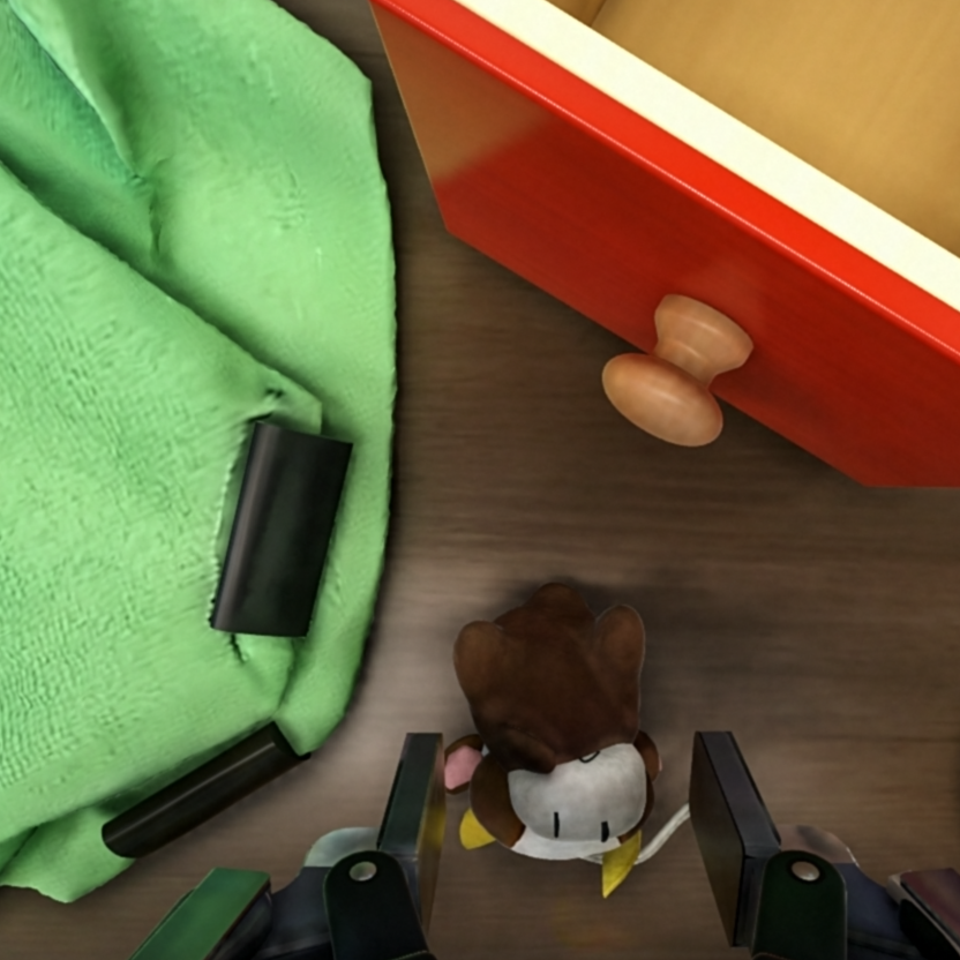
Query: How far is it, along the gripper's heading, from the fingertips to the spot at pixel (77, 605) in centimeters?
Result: Roughly 1.9 centimetres.
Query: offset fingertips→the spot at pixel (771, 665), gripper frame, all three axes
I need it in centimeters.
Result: Right by 5.3 centimetres; up by 0.9 centimetres; forward by 2.9 centimetres.
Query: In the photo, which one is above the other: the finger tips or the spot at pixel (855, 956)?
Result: The finger tips.
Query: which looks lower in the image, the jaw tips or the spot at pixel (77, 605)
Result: The jaw tips.
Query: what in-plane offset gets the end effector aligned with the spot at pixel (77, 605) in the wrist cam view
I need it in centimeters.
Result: Left by 11.3 centimetres; up by 2.9 centimetres.
